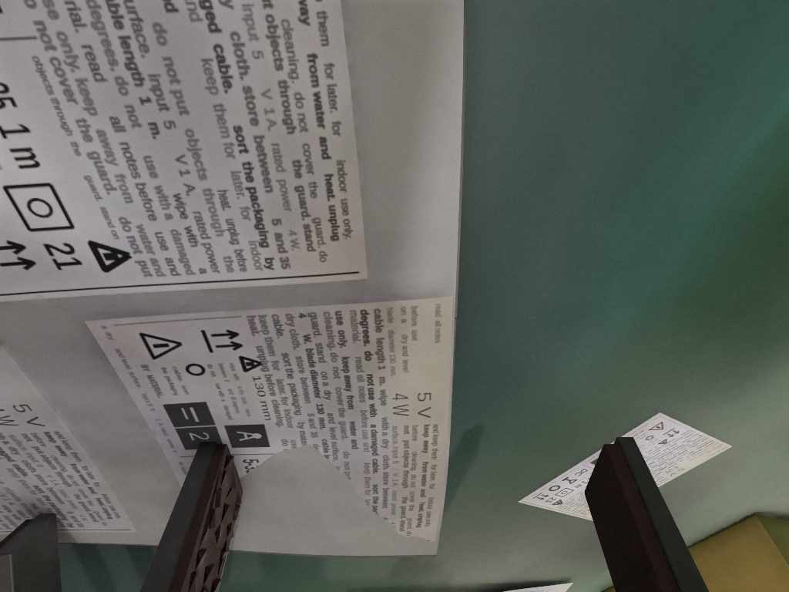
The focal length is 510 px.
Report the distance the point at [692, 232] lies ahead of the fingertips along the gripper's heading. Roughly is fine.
Around 6 centimeters.
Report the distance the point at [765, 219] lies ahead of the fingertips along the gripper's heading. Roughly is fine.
Around 6 centimeters.
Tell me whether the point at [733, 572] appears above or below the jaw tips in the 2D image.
Below.
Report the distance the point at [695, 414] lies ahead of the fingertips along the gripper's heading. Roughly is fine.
Around 7 centimeters.
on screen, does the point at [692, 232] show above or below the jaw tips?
Above.
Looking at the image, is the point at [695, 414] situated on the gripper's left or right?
Right.
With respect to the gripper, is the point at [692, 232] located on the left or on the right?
Right.
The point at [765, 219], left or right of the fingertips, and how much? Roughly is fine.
10 centimeters right.
